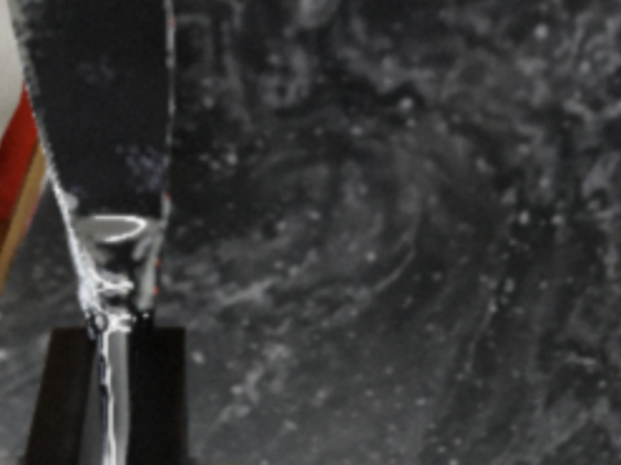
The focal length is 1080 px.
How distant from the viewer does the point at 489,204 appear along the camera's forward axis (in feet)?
0.717

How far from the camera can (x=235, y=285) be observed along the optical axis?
223 millimetres

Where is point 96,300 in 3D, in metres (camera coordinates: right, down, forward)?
(-0.029, 0.009, 0.146)

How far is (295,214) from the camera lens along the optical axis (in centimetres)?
21.7

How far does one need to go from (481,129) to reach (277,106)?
3.9 cm

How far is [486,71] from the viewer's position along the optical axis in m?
0.205

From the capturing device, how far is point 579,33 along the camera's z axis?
0.203 m

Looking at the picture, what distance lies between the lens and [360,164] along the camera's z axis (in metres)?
0.212

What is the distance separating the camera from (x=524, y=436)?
248 mm

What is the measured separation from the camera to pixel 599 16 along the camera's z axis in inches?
7.94

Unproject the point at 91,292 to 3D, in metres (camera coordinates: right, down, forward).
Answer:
(-0.030, 0.008, 0.146)

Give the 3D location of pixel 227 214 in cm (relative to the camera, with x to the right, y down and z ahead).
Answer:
(-1.7, -0.3, 21.6)

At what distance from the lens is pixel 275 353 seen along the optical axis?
0.232m
